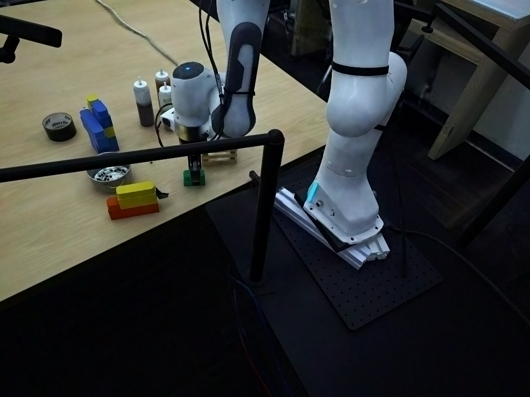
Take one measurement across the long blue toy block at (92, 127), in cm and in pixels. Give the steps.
Physical span ≈ 13.8 cm
Opposite edges: (81, 110), (106, 146)
Apparent span = √((106 − 81)² + (146 − 110)²) = 44 px
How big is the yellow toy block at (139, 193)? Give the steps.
Physical span ≈ 11.3 cm
Opposite edges: (117, 198), (159, 190)
Apparent span = √((159 − 117)² + (198 − 190)²) = 43 px
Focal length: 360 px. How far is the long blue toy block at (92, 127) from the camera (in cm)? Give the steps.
Distance from the camera = focal length × physical span / apparent span = 360 × 13.8 / 44 = 112.9 cm
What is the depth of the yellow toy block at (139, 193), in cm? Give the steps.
Distance from the camera = focal length × physical span / apparent span = 360 × 11.3 / 43 = 94.6 cm
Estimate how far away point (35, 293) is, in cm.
86.3
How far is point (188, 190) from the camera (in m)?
1.072
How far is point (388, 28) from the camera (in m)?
0.641
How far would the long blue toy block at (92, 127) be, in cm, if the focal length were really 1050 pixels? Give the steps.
Distance from the camera = focal length × physical span / apparent span = 1050 × 13.8 / 44 = 329.3 cm
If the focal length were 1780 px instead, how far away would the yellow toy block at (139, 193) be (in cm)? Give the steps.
Distance from the camera = focal length × physical span / apparent span = 1780 × 11.3 / 43 = 467.8 cm
